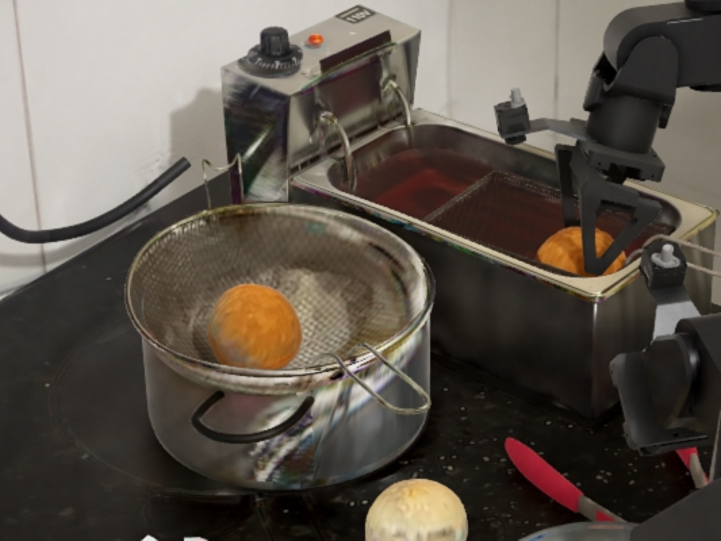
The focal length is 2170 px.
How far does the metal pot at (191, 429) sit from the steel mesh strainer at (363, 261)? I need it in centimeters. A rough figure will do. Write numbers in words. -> twenty-three centimetres
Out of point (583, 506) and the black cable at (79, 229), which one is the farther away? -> the black cable at (79, 229)
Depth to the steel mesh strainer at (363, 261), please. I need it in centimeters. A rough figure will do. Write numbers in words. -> one hundred eighty-five centimetres
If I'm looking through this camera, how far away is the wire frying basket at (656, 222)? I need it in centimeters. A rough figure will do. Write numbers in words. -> one hundred eighty-four centimetres
